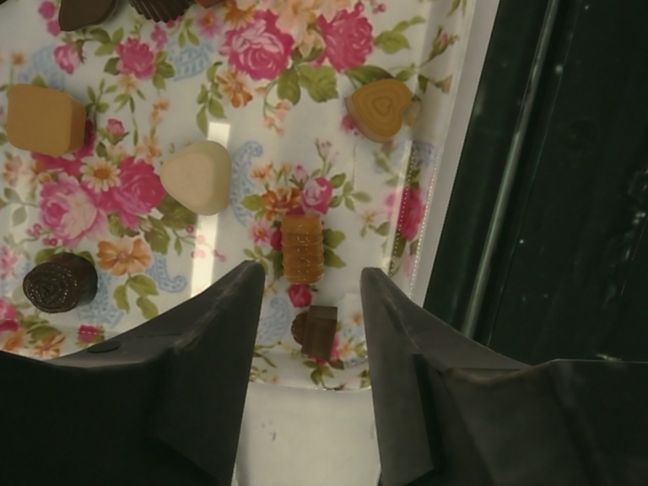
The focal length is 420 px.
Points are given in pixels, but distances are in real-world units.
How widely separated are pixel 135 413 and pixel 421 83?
0.591ft

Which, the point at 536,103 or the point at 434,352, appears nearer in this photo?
the point at 434,352

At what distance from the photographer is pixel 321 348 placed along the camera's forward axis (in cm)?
19.5

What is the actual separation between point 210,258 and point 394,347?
0.437ft

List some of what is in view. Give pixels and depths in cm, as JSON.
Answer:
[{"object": "tan heart-shaped chocolate", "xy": [382, 121], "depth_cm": 18.0}, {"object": "dark round chocolate", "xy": [53, 283], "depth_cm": 18.6}, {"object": "cream chocolate", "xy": [192, 180], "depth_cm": 18.0}, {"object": "caramel chocolate", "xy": [309, 261], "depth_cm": 19.1}]

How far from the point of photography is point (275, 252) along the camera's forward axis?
0.677 feet

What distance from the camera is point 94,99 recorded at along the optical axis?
189mm

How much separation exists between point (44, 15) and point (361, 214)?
165 millimetres

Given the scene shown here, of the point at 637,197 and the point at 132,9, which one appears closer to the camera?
the point at 132,9

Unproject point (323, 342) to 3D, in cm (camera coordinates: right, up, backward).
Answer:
(0.0, -4.6, -19.4)

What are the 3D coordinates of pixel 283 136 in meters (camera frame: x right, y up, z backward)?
(-0.019, 0.050, -0.196)

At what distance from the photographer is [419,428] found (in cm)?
7.4

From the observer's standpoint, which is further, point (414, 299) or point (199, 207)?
point (414, 299)

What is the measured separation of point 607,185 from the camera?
0.697 feet

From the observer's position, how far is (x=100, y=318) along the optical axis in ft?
0.68

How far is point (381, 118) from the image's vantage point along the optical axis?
0.588 ft

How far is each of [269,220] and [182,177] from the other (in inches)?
1.77

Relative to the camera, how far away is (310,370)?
0.696 feet
